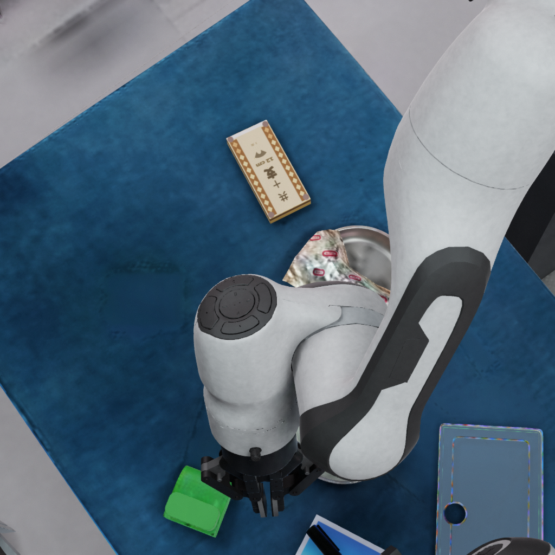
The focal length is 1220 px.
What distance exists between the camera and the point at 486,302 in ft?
4.764

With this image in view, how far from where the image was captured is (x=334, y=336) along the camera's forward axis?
1.043 m

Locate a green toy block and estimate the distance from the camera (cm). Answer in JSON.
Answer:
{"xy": [201, 516], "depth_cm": 135.2}

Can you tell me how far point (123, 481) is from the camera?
55.57 inches

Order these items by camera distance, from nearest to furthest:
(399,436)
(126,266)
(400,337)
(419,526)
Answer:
(400,337)
(399,436)
(419,526)
(126,266)

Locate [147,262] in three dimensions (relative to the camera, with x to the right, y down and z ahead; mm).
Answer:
(-159, -18, 1484)

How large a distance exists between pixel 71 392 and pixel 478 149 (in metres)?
0.735

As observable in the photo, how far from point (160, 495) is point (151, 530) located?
0.041m

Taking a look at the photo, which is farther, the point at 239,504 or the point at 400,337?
the point at 239,504

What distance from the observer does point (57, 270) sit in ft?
4.876

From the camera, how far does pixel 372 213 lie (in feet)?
4.887

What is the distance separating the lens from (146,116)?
5.047 ft

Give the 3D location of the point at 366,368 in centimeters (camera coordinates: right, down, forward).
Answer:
(7.0, 7.2, 96.6)

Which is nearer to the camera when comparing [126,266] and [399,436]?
[399,436]

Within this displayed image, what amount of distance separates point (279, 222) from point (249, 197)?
49mm

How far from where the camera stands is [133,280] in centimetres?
147.9

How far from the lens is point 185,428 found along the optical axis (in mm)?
1425

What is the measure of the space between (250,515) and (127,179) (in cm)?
44.3
